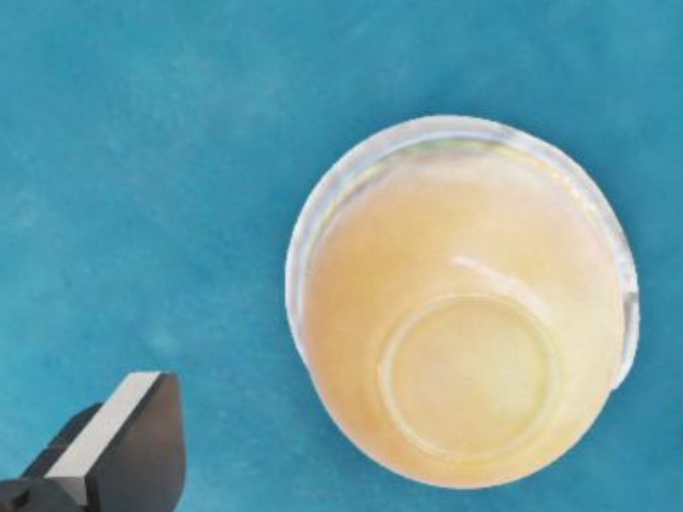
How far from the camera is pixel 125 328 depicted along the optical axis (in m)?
0.239

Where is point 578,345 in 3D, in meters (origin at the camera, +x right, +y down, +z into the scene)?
(0.047, 0.018, 0.171)

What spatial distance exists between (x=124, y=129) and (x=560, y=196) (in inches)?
4.32

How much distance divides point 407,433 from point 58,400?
0.113 meters

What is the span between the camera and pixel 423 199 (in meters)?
0.182

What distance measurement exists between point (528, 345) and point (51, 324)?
133mm

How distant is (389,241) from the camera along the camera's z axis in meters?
0.177

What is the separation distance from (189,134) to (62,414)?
85 mm

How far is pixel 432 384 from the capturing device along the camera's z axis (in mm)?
173

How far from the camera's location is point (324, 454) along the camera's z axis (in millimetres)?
244

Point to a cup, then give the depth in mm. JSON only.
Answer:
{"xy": [460, 271], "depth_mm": 169}

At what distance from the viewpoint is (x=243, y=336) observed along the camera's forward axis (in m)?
0.237

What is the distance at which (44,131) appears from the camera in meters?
0.228

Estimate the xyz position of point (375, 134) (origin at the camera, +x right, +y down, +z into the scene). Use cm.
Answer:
(0.9, -3.0, 21.9)

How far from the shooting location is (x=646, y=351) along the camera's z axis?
228 mm
